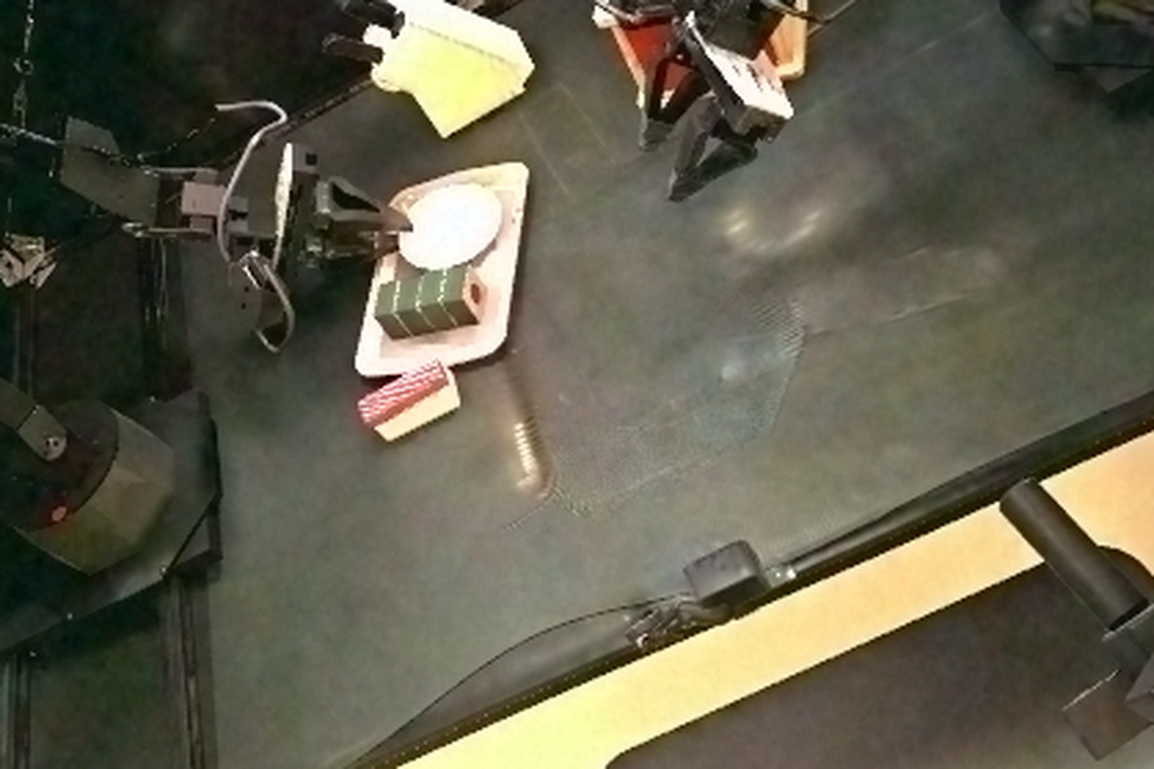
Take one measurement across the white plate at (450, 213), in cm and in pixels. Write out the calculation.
Physical size ≈ 9.9 cm
Edges: (411, 264), (485, 190)
Size in pixels = sqrt((485 - 411)^2 + (264 - 190)^2) = 105 px
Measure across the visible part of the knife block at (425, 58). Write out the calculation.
Physical size ≈ 14.3 cm
Edges: (371, 33), (509, 99)
Size in pixels = sqrt((509 - 371)^2 + (99 - 33)^2) = 153 px
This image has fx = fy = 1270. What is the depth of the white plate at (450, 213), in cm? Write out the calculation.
Distance = focal length * physical size / size in pixels = 1270 * 9.9 / 105 = 119.7 cm
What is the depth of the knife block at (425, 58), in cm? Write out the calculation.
Distance = focal length * physical size / size in pixels = 1270 * 14.3 / 153 = 118.7 cm
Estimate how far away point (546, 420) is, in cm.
99.8
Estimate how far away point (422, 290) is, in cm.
107.7
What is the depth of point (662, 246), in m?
1.048
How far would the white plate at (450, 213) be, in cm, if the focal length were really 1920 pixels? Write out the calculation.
Distance = focal length * physical size / size in pixels = 1920 * 9.9 / 105 = 181.0 cm
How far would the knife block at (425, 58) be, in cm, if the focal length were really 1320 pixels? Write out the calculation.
Distance = focal length * physical size / size in pixels = 1320 * 14.3 / 153 = 123.4 cm
